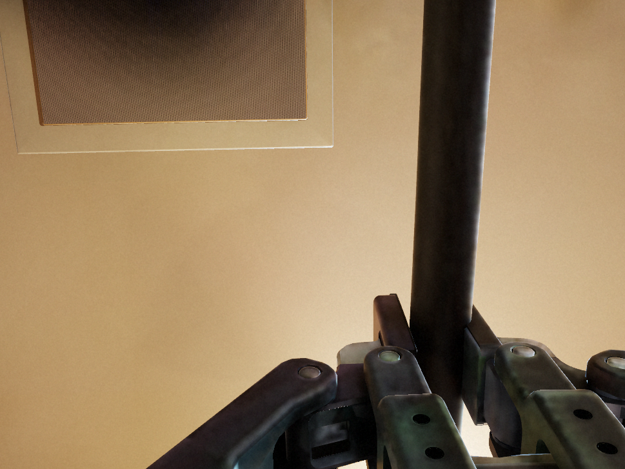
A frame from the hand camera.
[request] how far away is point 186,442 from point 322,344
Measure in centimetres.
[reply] 42.3 cm.
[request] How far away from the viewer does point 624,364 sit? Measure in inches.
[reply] 4.7 in.
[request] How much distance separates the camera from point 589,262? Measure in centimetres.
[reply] 50.2 cm.
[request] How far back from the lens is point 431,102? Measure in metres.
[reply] 0.131 m.
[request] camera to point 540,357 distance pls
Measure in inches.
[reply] 4.8 in.
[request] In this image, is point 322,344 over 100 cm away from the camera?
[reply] No.
